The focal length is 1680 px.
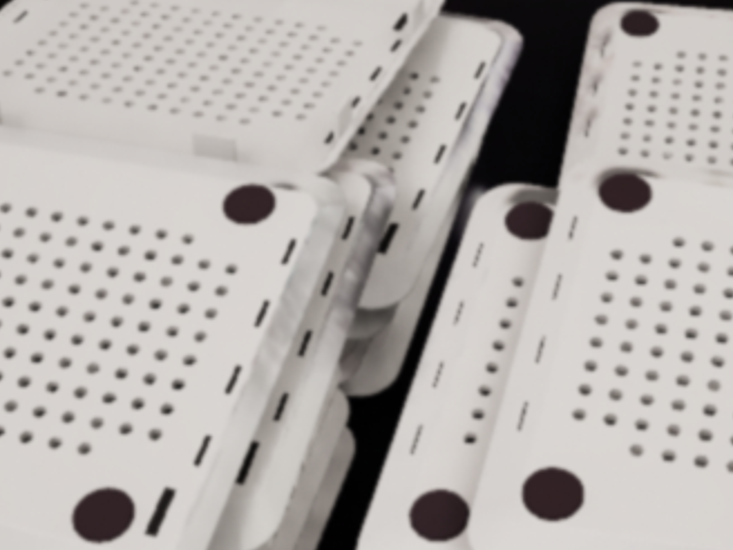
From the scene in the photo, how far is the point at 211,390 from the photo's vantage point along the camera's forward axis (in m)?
0.30

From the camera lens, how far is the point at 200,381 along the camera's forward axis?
11.99 inches

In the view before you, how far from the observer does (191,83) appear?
0.39 meters

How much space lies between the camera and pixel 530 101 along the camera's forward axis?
0.46m

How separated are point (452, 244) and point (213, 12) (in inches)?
3.29

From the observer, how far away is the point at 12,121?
1.217ft

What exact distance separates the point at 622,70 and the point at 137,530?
0.673 ft

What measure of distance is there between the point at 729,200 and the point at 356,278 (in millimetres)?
76

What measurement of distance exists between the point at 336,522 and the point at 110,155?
95 millimetres

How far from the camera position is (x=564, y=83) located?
0.46 metres

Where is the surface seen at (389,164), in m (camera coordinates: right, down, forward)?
(0.005, -0.025, 0.384)

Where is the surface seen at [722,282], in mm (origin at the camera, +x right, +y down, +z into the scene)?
(67, 2, 311)

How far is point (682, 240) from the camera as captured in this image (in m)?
0.32

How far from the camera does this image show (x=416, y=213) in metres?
0.37

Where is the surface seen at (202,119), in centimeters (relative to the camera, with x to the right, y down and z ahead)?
(-3.6, -3.4, 37.1)

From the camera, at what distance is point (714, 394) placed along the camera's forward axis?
11.56 inches
